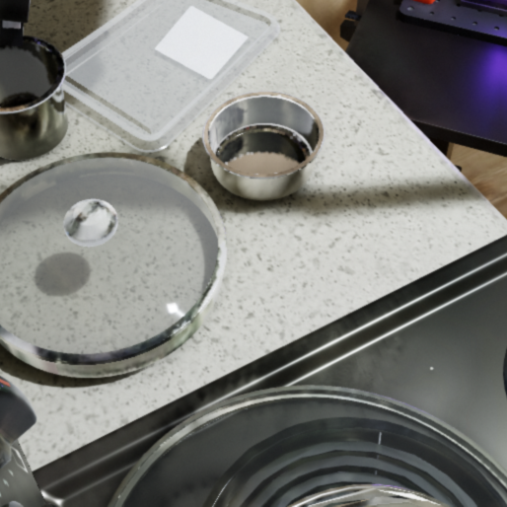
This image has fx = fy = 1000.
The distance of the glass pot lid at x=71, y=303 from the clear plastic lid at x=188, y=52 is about 34.5 centimeters.
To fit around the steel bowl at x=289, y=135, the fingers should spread 10.7 centimeters.
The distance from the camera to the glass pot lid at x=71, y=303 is 80.4 centimeters.
